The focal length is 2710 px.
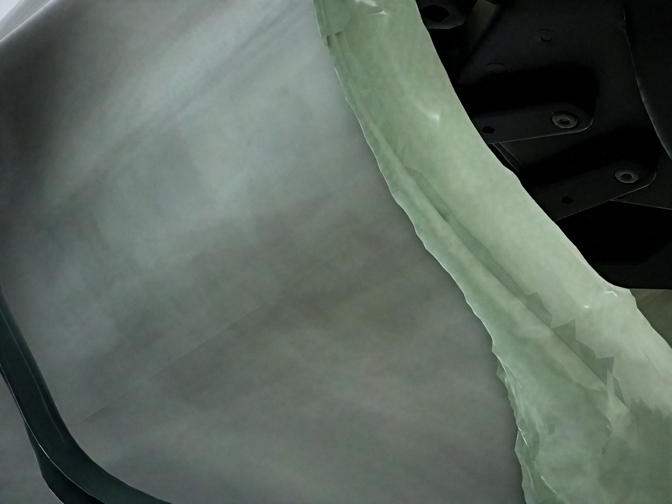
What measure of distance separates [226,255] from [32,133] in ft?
0.251

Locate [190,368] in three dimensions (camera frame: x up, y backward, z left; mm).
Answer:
(-23, -529, 28)

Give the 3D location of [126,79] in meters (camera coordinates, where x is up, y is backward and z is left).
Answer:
(0.035, -0.548, 0.042)

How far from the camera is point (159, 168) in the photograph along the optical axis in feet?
1.735

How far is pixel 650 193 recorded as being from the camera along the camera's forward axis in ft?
1.971

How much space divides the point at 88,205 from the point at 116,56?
0.031 metres

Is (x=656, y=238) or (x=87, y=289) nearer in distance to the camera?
(x=87, y=289)

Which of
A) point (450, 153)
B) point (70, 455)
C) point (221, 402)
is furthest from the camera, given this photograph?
point (221, 402)

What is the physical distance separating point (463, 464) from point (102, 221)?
9.3 cm

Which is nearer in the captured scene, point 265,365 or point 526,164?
point 265,365

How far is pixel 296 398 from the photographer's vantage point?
1.691 ft

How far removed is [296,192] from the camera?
498 millimetres

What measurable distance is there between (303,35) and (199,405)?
0.082 metres

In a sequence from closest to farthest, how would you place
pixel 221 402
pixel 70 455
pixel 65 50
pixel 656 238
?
1. pixel 70 455
2. pixel 221 402
3. pixel 65 50
4. pixel 656 238

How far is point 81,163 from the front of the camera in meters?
0.552

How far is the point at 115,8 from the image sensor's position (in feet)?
1.823

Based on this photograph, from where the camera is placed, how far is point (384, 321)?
1.614 ft

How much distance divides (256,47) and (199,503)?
0.101 meters

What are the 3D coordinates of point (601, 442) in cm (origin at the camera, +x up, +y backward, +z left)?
(-3.2, -45.4, -4.4)

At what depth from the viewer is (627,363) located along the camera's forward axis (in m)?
0.452

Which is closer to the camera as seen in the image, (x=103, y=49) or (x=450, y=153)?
(x=450, y=153)

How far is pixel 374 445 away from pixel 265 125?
6.4cm

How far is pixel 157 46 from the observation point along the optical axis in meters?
0.542
